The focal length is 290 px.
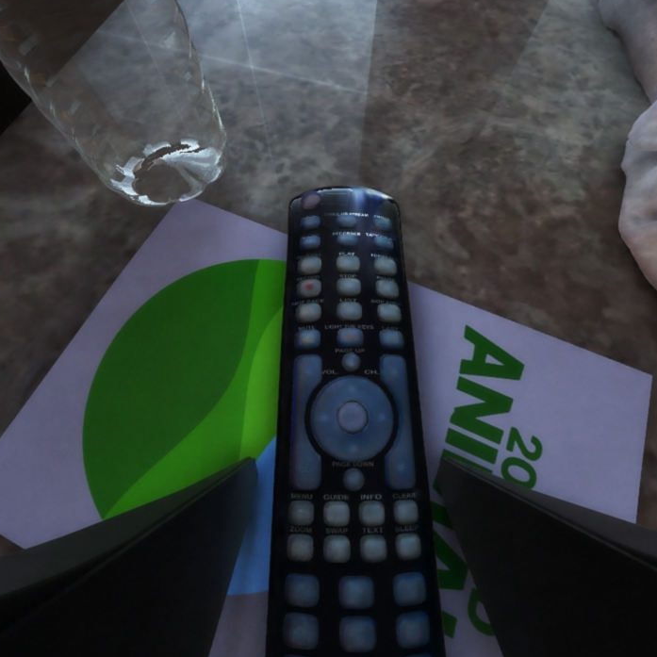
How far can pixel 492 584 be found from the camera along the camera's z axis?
70mm

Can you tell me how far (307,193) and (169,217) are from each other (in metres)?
0.073

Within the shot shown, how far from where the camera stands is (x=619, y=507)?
0.336 ft

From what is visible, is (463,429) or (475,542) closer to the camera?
(475,542)

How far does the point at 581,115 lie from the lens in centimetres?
17.4

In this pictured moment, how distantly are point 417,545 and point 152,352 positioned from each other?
0.118m

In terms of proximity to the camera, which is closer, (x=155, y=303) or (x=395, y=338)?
(x=395, y=338)

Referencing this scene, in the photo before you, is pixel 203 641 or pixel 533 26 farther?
pixel 533 26

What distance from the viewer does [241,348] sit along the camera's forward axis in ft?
0.400

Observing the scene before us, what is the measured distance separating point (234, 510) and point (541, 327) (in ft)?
0.465

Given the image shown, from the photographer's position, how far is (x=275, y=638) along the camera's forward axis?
0.240 feet

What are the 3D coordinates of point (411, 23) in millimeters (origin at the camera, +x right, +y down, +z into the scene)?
(57, -207, 203)

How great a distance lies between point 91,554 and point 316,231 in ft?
0.351

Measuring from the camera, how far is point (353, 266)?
0.108 meters

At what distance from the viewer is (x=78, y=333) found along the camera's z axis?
0.410 ft

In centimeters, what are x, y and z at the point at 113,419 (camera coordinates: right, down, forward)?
(-8.4, 3.6, 11.4)

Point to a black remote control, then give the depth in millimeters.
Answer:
[360,390], 91 millimeters

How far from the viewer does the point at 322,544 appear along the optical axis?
0.257 ft
